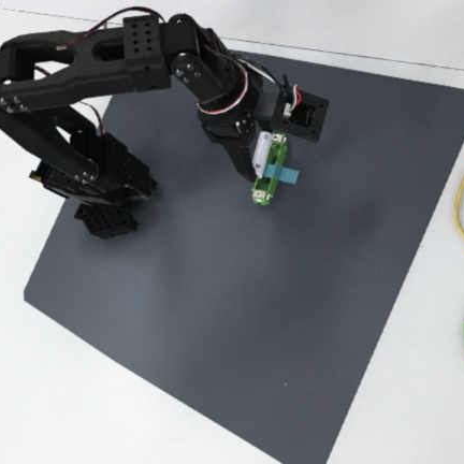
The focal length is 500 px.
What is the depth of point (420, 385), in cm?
44.8
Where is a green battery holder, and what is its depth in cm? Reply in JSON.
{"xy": [262, 197], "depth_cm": 54.6}
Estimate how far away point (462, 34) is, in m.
0.544
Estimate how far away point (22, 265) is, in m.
0.656
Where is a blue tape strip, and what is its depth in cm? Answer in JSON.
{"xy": [288, 177], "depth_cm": 55.9}
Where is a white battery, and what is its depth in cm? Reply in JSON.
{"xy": [263, 148], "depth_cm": 52.9}
